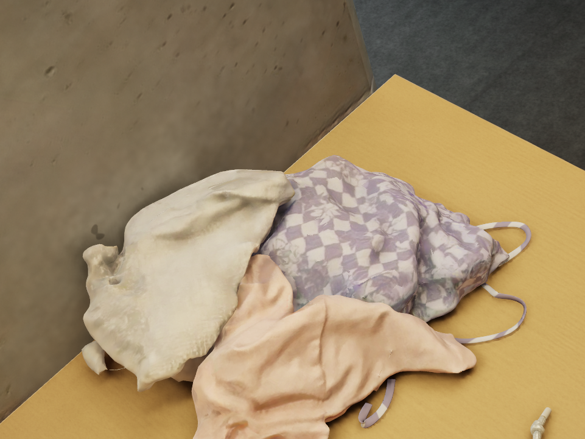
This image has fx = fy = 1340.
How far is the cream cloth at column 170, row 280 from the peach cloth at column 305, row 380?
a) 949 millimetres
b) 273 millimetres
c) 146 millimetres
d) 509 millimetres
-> c) 146 millimetres
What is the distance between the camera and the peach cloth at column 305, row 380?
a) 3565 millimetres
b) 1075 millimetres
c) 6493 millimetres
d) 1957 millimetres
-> b) 1075 millimetres
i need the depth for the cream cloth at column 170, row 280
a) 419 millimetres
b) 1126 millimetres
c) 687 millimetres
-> b) 1126 millimetres
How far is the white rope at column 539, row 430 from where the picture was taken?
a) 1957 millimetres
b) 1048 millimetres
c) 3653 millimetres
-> b) 1048 millimetres
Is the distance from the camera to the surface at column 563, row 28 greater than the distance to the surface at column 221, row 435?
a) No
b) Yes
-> b) Yes
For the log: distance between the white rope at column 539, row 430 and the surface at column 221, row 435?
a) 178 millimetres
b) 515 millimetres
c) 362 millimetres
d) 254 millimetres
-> d) 254 millimetres
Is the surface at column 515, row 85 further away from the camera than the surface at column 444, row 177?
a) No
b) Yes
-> b) Yes
